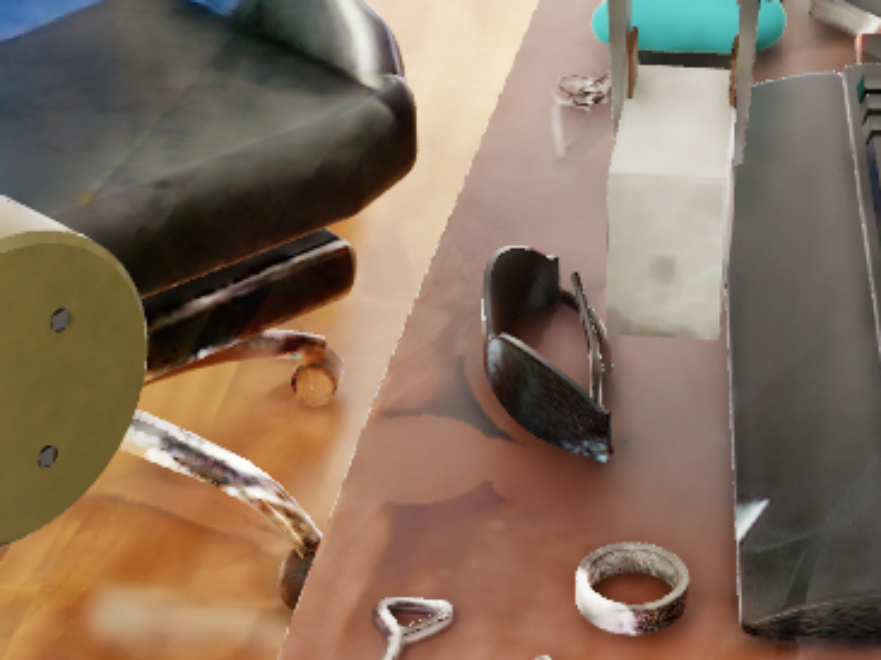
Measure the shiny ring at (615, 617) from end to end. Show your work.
True size ≈ 4.4 cm
Endpoints: (575, 587), (687, 587)
Size in pixels = 687 - 575 = 112 px
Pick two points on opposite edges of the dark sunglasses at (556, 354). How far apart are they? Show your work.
True size ≈ 6.0 cm
Endpoints: (483, 354), (610, 354)
Size in pixels = 610 - 483 = 127 px
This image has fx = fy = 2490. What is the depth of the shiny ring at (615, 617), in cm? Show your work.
Depth = focal length · true size / size in pixels = 2490 · 4.4 / 112 = 97.8 cm
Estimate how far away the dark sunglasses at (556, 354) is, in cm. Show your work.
Depth = focal length · true size / size in pixels = 2490 · 6.0 / 127 = 117.6 cm
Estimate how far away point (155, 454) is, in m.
2.19
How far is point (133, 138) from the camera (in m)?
1.89
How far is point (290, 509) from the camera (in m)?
2.15
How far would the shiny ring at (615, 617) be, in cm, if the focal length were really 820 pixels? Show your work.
Depth = focal length · true size / size in pixels = 820 · 4.4 / 112 = 32.2 cm
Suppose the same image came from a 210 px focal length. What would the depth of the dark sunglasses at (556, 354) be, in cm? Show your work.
Depth = focal length · true size / size in pixels = 210 · 6.0 / 127 = 9.9 cm
